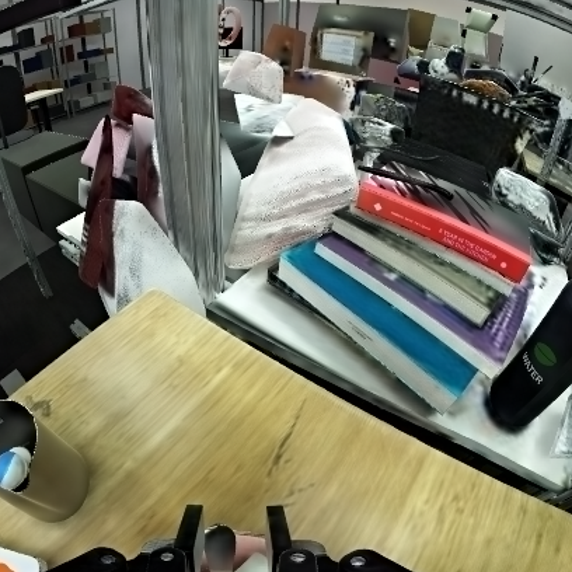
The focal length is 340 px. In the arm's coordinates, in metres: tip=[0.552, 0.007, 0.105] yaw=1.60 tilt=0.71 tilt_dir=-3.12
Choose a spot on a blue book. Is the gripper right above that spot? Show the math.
Blue book: pixel (425, 363)
Spot straight below the gripper: (236, 532)
Error right in the image ≈ 0.191 m
Error up in the image ≈ 0.152 m
Image right, in the arm's axes = (cos(yaw), sin(yaw)) = (cos(1.60), sin(1.60)) = (-0.029, 1.000)
Image up, in the arm's axes = (-sin(yaw), cos(yaw)) = (-1.000, -0.029)
Move = error right * image right + error up * image up = 0.191 * (-0.029, 1.000) + 0.152 * (-1.000, -0.029) = (-0.158, 0.187) m
Target = tip + move = (0.552, 0.007) + (-0.158, 0.187) = (0.394, 0.194) m
Length of the move = sqrt((-0.158)^2 + 0.187^2) = 0.245 m
Lined up (within 0.02 m)? 0.245 >= 0.02, so no
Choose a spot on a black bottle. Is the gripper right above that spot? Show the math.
Black bottle: pixel (532, 366)
Spot straight below the gripper: (236, 532)
Error right in the image ≈ 0.310 m
Error up in the image ≈ 0.114 m
Image right, in the arm's axes = (cos(yaw), sin(yaw)) = (cos(1.60), sin(1.60)) = (-0.029, 1.000)
Image up, in the arm's axes = (-sin(yaw), cos(yaw)) = (-1.000, -0.029)
Move = error right * image right + error up * image up = 0.310 * (-0.029, 1.000) + 0.114 * (-1.000, -0.029) = (-0.123, 0.307) m
Target = tip + move = (0.552, 0.007) + (-0.123, 0.307) = (0.429, 0.314) m
Length of the move = sqrt((-0.123)^2 + 0.307^2) = 0.331 m
Lined up (within 0.02 m)? 0.331 >= 0.02, so no
